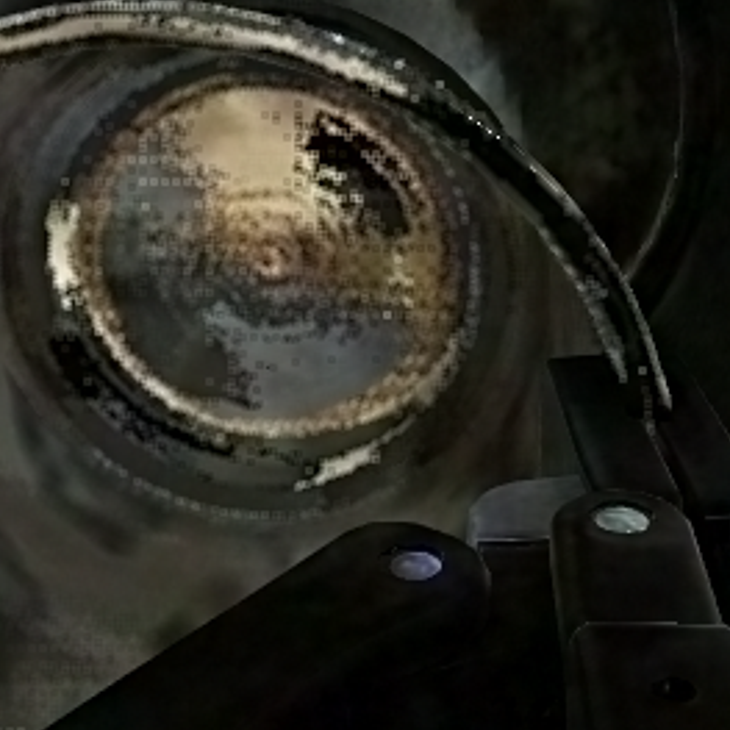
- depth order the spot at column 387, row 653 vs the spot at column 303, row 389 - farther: spot at column 303, row 389
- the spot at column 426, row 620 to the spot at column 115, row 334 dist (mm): 134
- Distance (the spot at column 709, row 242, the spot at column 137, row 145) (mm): 183
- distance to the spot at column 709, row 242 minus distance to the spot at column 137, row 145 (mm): 137
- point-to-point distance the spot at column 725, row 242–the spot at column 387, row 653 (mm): 258
